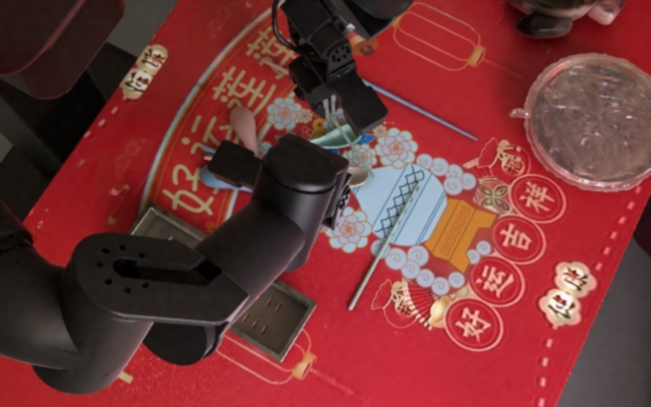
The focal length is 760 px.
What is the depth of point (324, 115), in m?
1.134
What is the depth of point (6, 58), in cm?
73.9
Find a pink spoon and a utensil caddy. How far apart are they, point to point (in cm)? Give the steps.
Pink spoon: at (240, 126), depth ≈ 117.4 cm
Utensil caddy: at (279, 345), depth ≈ 109.4 cm
Offset across the image ≈ 32.8 cm
Depth offset = 117.4 - 109.4 = 8.0 cm
Straight-line distance = √(offset across the image² + depth offset²) = √(32.8² + 8.0²) = 33.8 cm
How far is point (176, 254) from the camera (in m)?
0.594
